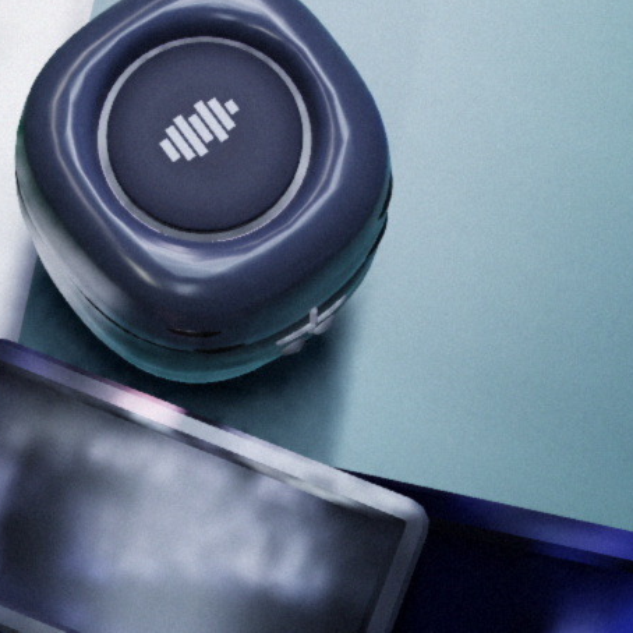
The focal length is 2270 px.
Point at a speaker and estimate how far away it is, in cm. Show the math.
Location: (202, 133)
Opposite edges: (89, 21), (322, 331)
Apparent size = sqrt((322 - 89)**2 + (331 - 21)**2) = 388 px
Actual size ~ 12.6 cm
Depth = focal length * actual size / apparent size = 2270 * 12.6 / 388 = 73.7 cm
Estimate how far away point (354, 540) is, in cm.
69.7
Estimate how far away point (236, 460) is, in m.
0.701
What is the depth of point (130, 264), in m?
0.686
